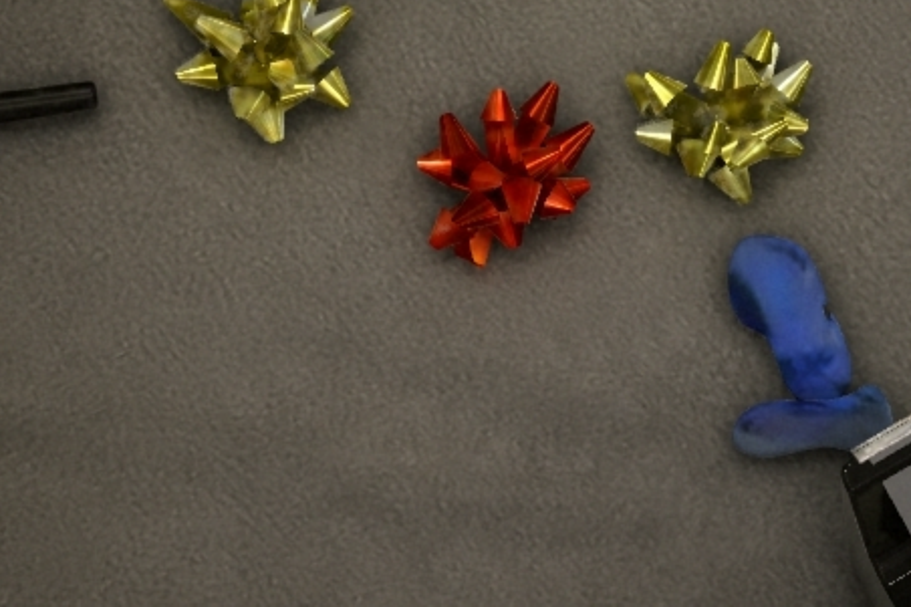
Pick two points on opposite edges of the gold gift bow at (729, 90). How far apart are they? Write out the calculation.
Real size ≈ 6.0 cm
Edge pixels: (681, 161), (770, 32)
Size in pixels = √((770 − 681)² + (161 − 32)²) = 157 px
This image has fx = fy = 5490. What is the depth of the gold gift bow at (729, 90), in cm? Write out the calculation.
Depth = focal length × real size / size in pixels = 5490 × 6.0 / 157 = 209.8 cm
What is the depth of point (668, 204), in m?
2.055
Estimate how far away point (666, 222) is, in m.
2.052
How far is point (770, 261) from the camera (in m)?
2.035
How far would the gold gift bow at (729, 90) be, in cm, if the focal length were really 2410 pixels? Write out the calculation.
Depth = focal length × real size / size in pixels = 2410 × 6.0 / 157 = 92.1 cm
